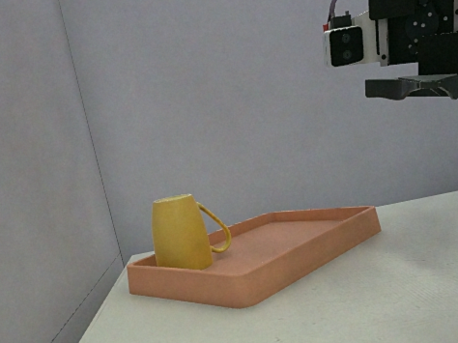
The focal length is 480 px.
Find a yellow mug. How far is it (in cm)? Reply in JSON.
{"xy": [172, 233], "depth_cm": 64.7}
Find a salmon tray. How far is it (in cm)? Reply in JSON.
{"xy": [295, 252], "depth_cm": 60.0}
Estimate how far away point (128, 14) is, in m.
0.965
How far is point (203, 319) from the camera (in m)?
0.528
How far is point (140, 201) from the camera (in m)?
1.024
